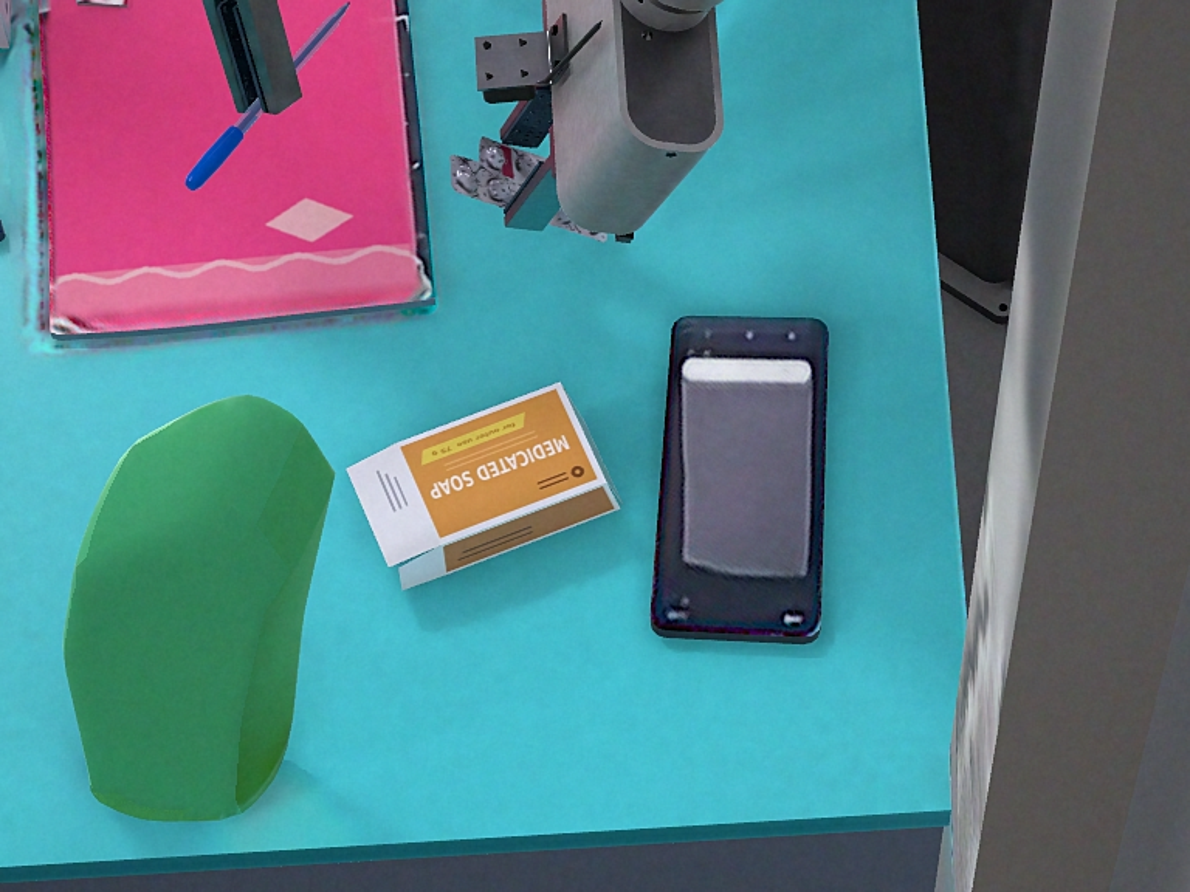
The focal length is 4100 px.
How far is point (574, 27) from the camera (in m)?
1.839
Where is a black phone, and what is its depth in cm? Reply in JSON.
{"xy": [729, 516], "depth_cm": 193.2}
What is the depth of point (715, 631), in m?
1.905
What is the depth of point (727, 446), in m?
1.949
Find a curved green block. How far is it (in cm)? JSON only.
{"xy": [189, 627], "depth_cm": 177.5}
